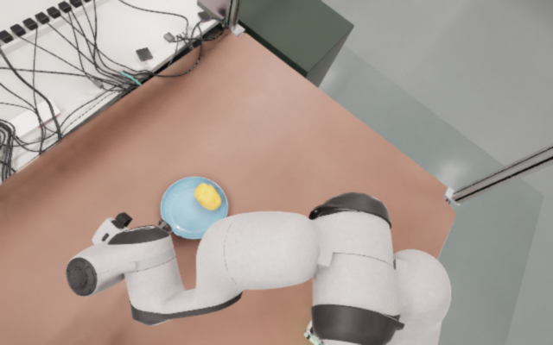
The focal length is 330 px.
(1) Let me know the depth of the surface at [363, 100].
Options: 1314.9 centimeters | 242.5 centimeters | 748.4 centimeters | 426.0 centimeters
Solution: 242.5 centimeters
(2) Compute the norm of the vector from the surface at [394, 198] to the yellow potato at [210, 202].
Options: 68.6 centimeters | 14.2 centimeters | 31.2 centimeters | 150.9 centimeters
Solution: 68.6 centimeters
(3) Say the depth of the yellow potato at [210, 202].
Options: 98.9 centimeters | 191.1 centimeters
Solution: 98.9 centimeters
